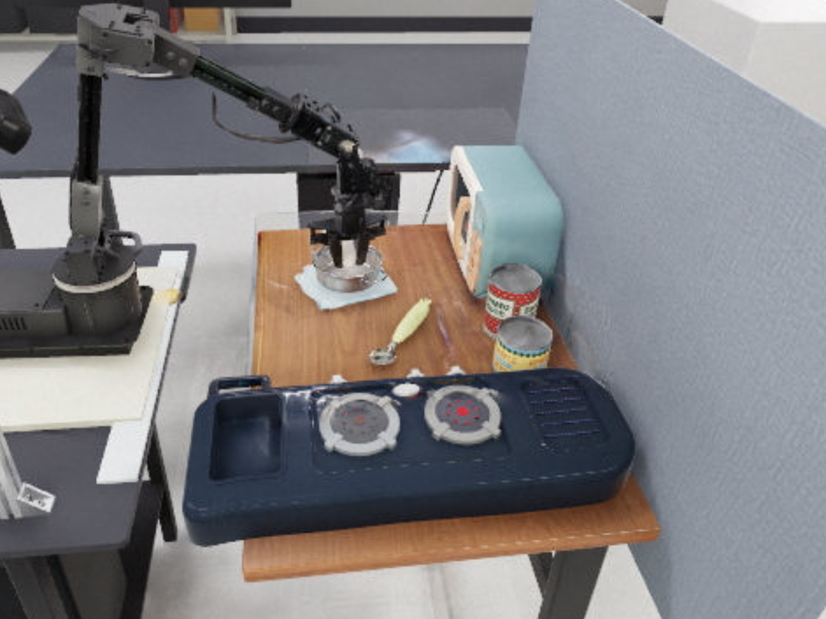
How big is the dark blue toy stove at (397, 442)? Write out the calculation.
Actual size ≈ 45.1 cm
Endpoints: (187, 465), (624, 418)
Size in pixels = √((624 - 187)² + (465 - 418)²) = 440 px
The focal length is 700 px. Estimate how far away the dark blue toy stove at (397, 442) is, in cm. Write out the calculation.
Distance = focal length · actual size / size in pixels = 700 · 45.1 / 440 = 71.8 cm
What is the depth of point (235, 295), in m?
2.103
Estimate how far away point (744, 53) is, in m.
2.299
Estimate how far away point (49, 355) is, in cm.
84.7
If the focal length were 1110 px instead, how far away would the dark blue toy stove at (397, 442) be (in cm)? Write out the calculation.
Distance = focal length · actual size / size in pixels = 1110 · 45.1 / 440 = 113.8 cm
